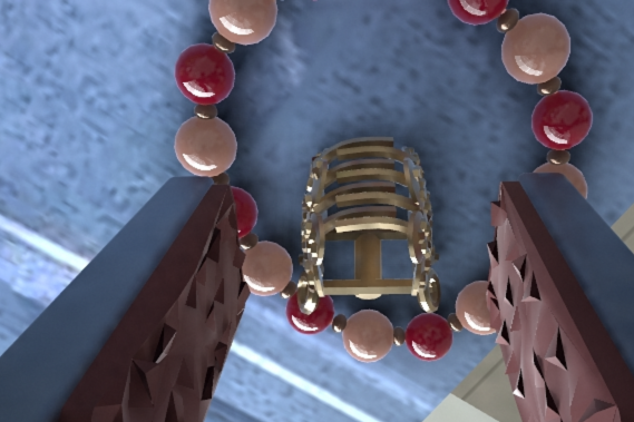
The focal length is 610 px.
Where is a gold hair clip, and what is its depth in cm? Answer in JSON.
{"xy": [367, 251], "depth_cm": 8.7}
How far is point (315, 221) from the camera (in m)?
0.074
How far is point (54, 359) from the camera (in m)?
0.040
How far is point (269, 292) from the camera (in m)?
0.089
